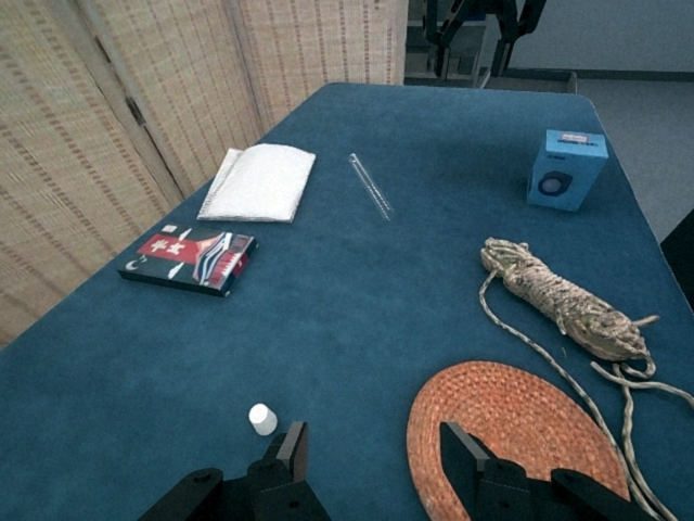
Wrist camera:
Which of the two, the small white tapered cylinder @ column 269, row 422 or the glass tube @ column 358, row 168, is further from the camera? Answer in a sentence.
Of the pair the small white tapered cylinder @ column 269, row 422 and the glass tube @ column 358, row 168, the one farther out is the glass tube.
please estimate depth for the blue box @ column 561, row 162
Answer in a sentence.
The blue box @ column 561, row 162 is at a depth of 41.1 centimeters.
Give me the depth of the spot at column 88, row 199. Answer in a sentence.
The spot at column 88, row 199 appears at a camera distance of 59.2 centimeters.
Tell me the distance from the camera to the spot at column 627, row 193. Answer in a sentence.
The image puts the spot at column 627, row 193 at a depth of 47.2 centimeters.
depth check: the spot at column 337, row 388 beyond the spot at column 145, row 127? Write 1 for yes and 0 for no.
0
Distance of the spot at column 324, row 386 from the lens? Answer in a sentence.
The camera's distance to the spot at column 324, row 386 comes out to 29.0 centimeters.
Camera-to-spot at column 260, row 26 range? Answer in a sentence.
Relative to the camera, the spot at column 260, row 26 sits at a depth of 85.7 centimeters.
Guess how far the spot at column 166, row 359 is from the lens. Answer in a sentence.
In camera coordinates, the spot at column 166, row 359 has a depth of 31.9 centimeters.
